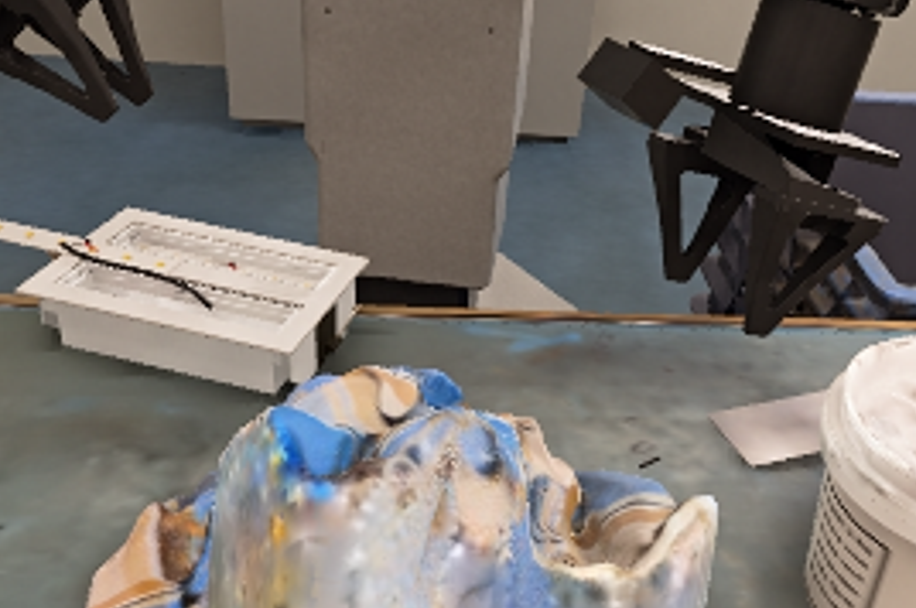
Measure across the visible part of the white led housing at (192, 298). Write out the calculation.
Physical span: about 16.1 cm
Edge pixels: (45, 267), (345, 331)
Span in the image = sqrt((345 - 45)^2 + (331 - 267)^2) = 307 px
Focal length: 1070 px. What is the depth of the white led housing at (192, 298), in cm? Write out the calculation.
Distance = focal length * physical span / span in the image = 1070 * 16.1 / 307 = 56.1 cm
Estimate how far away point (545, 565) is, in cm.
36.1
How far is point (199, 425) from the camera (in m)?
0.540
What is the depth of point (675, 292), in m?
2.314
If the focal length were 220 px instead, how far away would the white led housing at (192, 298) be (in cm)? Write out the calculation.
Distance = focal length * physical span / span in the image = 220 * 16.1 / 307 = 11.5 cm
